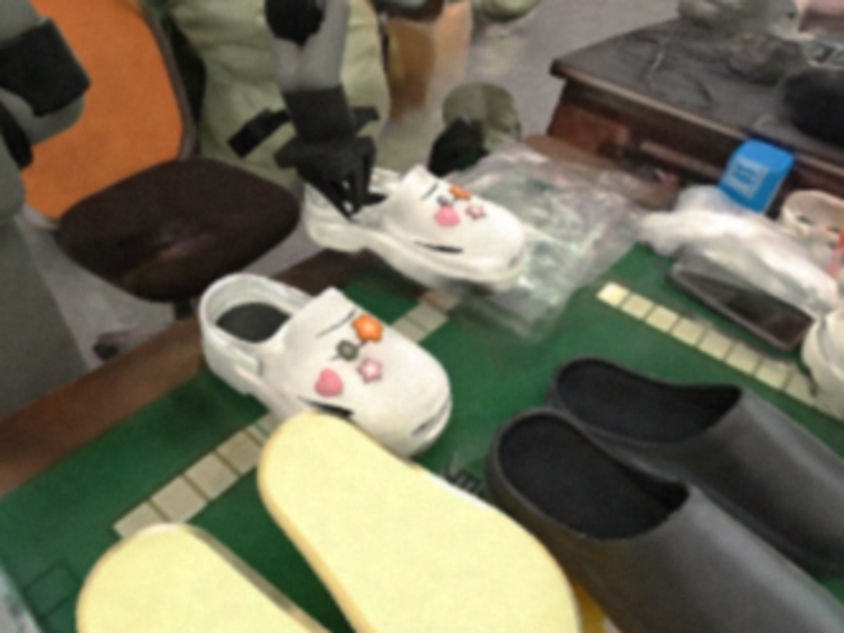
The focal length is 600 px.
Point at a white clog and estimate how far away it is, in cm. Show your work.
Position in the image: (453, 240)
Endpoints: (398, 269), (434, 175)
Size in the image = √((434 − 398)² + (269 − 175)²) = 101 px
True size ≈ 10.4 cm
Distance = focal length × true size ÷ size in the image = 600 × 10.4 ÷ 101 = 61.8 cm
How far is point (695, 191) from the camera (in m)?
0.834
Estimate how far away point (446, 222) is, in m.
0.588
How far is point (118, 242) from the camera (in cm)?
115.0
